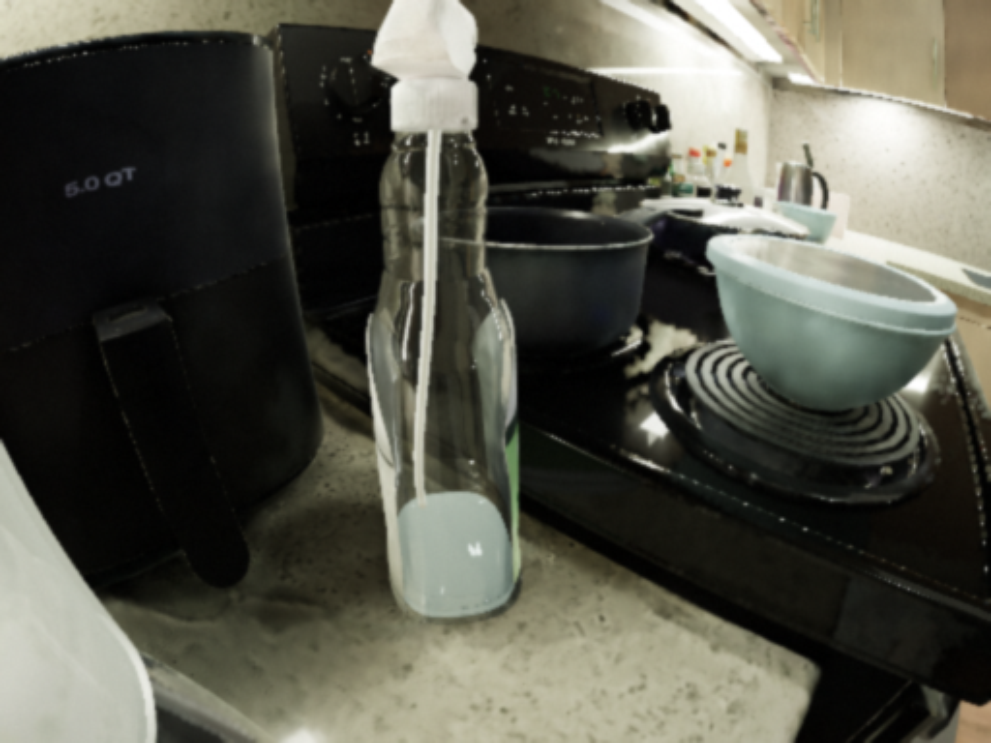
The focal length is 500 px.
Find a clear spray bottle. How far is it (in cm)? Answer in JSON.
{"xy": [459, 329], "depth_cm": 17.6}
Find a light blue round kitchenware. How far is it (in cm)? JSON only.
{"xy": [893, 287], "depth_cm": 24.4}
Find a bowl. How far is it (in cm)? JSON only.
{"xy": [792, 360], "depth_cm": 25.6}
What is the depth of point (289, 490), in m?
0.317
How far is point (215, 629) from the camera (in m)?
0.208
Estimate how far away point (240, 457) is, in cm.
27.0
